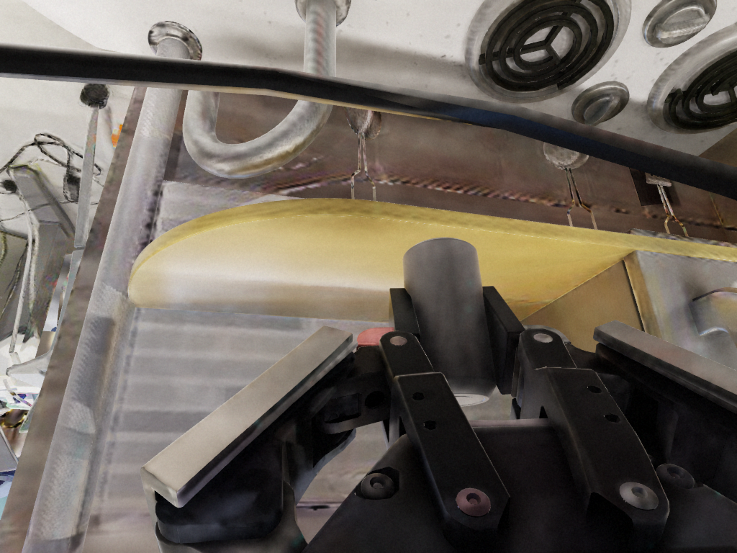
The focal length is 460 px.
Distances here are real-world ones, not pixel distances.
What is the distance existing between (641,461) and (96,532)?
268 mm

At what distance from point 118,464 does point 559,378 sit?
252mm

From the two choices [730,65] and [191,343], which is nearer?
[191,343]

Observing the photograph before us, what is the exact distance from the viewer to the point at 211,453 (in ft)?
0.256

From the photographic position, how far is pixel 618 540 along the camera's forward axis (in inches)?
2.70

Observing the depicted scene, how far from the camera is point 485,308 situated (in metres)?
0.154

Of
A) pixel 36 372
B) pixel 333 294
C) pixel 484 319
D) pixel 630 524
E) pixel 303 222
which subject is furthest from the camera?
pixel 36 372

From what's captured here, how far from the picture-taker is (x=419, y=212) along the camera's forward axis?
20.8cm

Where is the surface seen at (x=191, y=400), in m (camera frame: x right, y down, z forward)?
(-0.107, 0.075, 0.276)

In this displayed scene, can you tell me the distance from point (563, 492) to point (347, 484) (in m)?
0.226

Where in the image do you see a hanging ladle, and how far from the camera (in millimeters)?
[361,125], 364 millimeters

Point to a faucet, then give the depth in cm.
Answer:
(304, 131), 24.3 cm

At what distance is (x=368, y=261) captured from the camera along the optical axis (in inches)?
9.42

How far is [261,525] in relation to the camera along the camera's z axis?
7.4 centimetres

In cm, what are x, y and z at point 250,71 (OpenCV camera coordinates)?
(-1.1, -2.0, 4.3)

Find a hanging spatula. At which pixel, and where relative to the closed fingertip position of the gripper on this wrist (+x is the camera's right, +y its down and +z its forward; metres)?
(664, 183), offset (0.252, -0.099, 0.261)

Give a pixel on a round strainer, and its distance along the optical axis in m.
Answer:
(566,158), 0.413 m

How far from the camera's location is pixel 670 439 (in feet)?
0.348

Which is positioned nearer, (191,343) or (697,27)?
(191,343)

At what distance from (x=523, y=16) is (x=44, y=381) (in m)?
0.433

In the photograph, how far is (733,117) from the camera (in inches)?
18.51

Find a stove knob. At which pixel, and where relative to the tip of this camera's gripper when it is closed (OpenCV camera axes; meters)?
(607, 105), offset (0.210, -0.180, 0.281)
